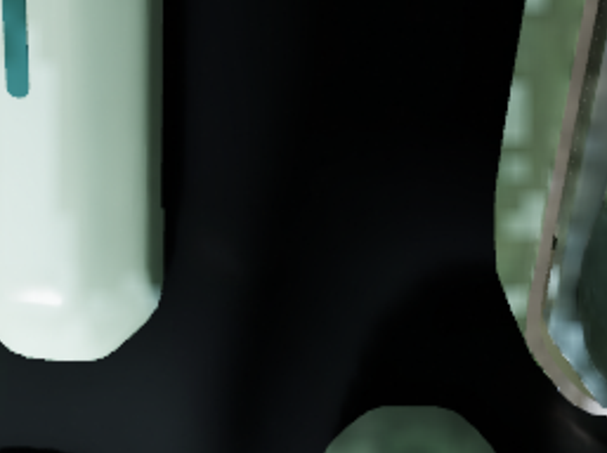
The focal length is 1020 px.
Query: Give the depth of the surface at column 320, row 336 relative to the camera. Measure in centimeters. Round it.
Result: 11cm
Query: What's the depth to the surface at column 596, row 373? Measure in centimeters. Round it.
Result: 8cm
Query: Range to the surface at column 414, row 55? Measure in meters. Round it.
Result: 0.10m
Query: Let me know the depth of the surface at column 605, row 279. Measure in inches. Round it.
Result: 3in
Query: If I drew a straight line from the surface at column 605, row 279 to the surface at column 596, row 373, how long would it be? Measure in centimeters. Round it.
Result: 1cm
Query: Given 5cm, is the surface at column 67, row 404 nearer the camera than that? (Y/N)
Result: N
